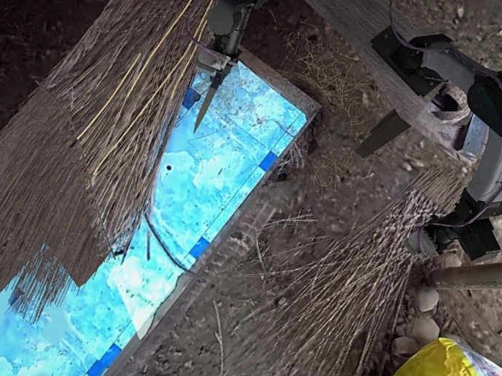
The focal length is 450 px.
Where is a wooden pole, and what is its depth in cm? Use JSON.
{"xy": [493, 276], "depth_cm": 119.9}
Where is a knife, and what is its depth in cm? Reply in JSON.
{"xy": [212, 92], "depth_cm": 110.7}
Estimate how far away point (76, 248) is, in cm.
103.2
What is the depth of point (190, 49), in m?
1.155
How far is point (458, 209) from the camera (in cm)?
103.1
